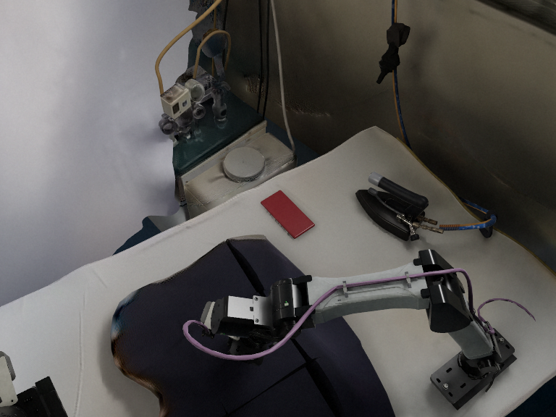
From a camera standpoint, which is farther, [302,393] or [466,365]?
[466,365]

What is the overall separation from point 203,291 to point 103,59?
79.5 centimetres

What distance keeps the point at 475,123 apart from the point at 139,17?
1.150 meters

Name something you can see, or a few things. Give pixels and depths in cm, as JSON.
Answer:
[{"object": "red rectangular block", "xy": [291, 216], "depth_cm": 137.5}, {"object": "short round cylinder", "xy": [240, 163], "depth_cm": 160.9}, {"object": "black steam iron", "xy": [396, 216], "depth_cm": 135.1}]

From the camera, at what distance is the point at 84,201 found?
1491 mm

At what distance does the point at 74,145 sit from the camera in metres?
1.438

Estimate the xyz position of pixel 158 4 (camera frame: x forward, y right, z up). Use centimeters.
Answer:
(163.2, -37.8, 64.7)

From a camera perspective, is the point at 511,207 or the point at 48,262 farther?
the point at 511,207

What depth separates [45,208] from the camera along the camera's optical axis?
135.7cm

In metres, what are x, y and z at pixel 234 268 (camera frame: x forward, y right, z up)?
(1.138, -0.097, -0.132)

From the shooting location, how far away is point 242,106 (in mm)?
1768

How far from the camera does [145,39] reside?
1628 millimetres

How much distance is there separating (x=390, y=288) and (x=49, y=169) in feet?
3.221

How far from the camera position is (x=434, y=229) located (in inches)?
50.67

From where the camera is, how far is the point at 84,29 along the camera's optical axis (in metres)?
1.375

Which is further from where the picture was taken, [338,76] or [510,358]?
[338,76]

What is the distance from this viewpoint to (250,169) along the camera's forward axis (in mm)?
1599

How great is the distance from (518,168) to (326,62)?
85.1 centimetres
